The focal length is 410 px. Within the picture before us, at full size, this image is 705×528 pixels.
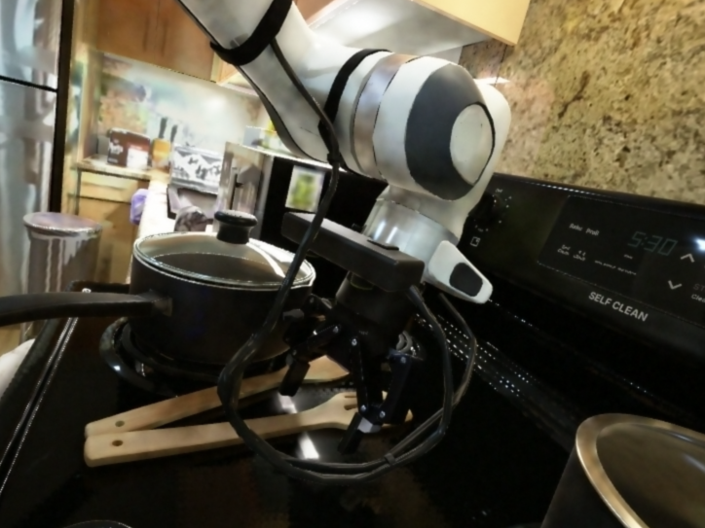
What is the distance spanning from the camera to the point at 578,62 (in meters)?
0.640

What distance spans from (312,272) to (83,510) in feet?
1.013

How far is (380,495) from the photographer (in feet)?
1.093

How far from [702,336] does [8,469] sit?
57.3 cm

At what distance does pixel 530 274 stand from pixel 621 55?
342 mm

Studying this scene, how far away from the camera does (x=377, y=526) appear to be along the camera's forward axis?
30.4 centimetres

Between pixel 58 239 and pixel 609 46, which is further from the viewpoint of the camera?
pixel 58 239

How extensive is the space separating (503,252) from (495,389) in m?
0.195

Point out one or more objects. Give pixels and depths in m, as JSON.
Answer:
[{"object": "black pot", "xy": [195, 317], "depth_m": 0.400}]

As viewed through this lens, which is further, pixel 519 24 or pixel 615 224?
pixel 519 24

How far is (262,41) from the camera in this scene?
273 millimetres

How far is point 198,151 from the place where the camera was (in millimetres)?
2016

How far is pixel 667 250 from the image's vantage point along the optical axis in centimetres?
42.6

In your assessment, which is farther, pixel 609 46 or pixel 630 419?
pixel 609 46

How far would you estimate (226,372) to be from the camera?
0.211m

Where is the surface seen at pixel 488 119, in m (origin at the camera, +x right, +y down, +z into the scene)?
(0.099, -0.107, 0.299)

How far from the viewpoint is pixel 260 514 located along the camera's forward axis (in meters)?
0.290

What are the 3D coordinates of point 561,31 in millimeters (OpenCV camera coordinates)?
(344, -384, 674)
